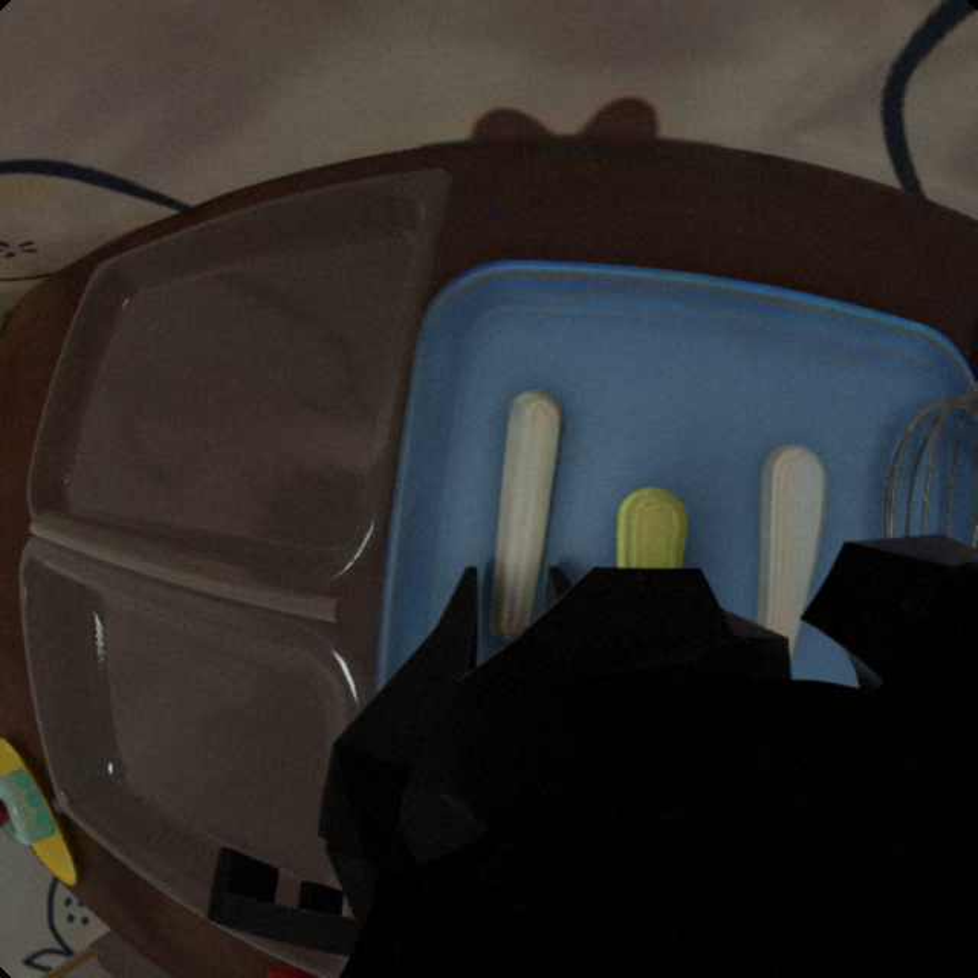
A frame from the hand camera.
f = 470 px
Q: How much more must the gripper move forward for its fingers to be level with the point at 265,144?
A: 14.0 cm
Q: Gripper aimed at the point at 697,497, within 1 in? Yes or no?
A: No
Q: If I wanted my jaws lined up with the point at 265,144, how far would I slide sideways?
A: Left by 11.6 cm
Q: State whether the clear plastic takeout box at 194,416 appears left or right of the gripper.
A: Left
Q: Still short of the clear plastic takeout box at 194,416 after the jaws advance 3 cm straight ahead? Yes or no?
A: Yes
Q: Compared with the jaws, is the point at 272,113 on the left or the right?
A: Left
